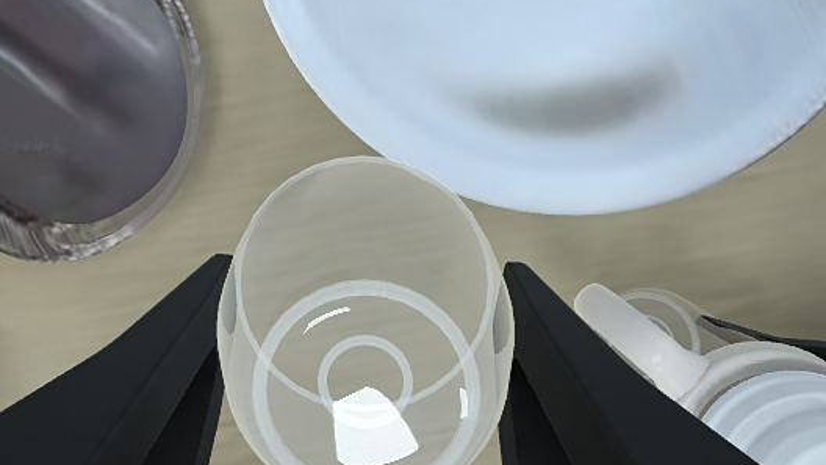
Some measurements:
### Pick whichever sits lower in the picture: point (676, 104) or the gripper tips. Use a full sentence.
The gripper tips are lower in the picture.

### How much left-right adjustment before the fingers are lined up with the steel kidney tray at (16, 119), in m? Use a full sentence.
Compared with the fingertips, the steel kidney tray at (16, 119) sits off to the side by 0.143 metres left.

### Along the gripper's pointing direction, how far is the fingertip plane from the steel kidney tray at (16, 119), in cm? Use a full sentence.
Only counting the approach direction, the steel kidney tray at (16, 119) is forward of the fingertip plane by 14.2 centimetres.

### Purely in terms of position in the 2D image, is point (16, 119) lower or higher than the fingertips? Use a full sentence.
Point (16, 119) is higher in the 2D image.

